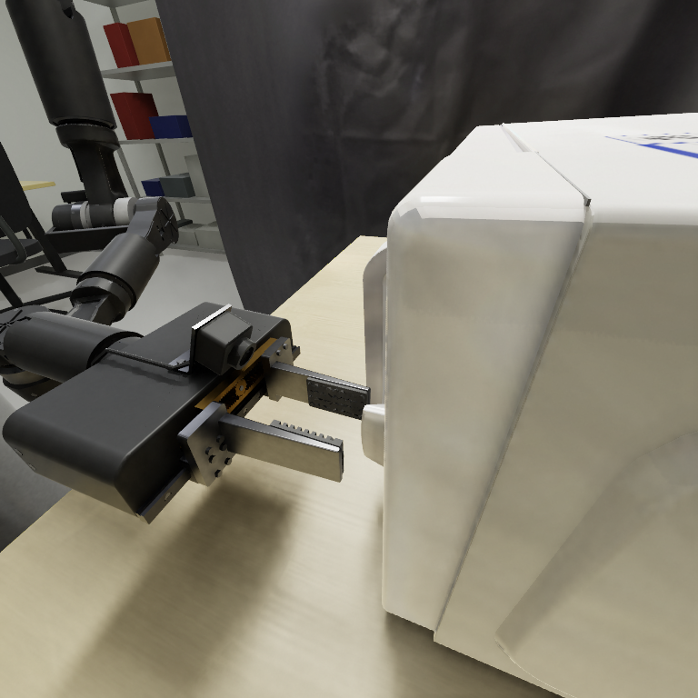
what's the real distance the spot at (33, 391) to the spot at (22, 375) It comes to 16 mm.
Report the depth value at the spot at (364, 417). That's 154 mm.
please estimate depth for the spot at (513, 567) 107 mm from the camera.
